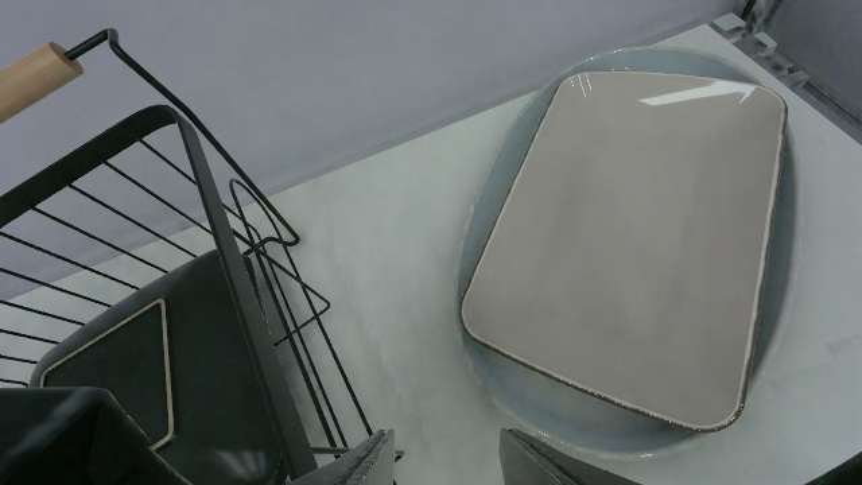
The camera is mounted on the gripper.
How far forward must the end effector still travel before its fingertips draw even with the squarish plate at pixel (609, 275)? 139 mm along the approach axis.
what's the side-to-side gap from the fingers to the surface at (692, 92) Looks like 192 mm to the right.
How far across, left or right, is the squarish plate at pixel (609, 275) from the jaws? Should be 116 mm to the right.
How far is the black wire dish rack at pixel (42, 76) from the end of the gripper fingers? Roughly 277 mm.
